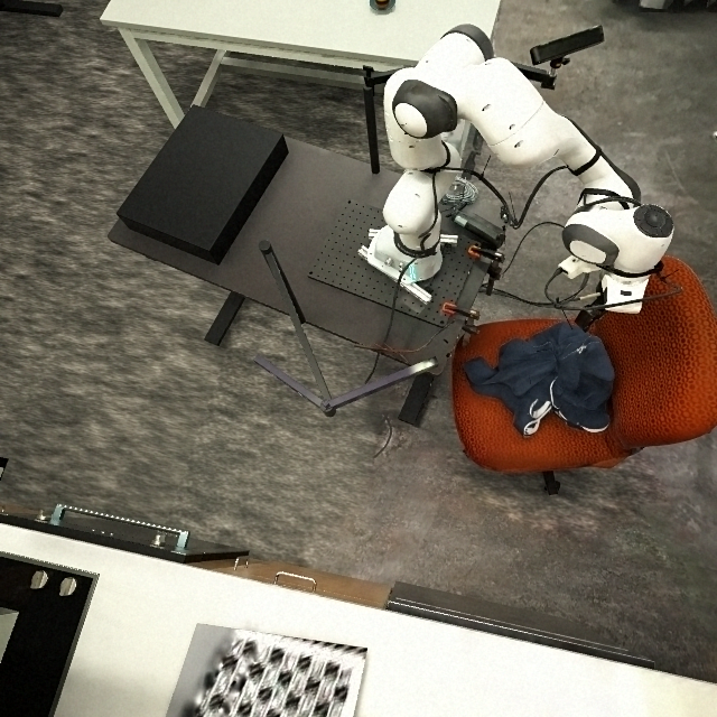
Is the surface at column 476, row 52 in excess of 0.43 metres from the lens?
yes
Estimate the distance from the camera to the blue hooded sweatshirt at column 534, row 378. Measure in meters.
~1.61 metres
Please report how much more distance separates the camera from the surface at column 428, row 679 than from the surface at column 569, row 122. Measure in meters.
~0.20 metres
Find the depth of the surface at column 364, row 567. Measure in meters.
~2.03 metres
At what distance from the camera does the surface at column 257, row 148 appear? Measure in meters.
~1.70 metres
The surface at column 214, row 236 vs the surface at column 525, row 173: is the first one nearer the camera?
yes
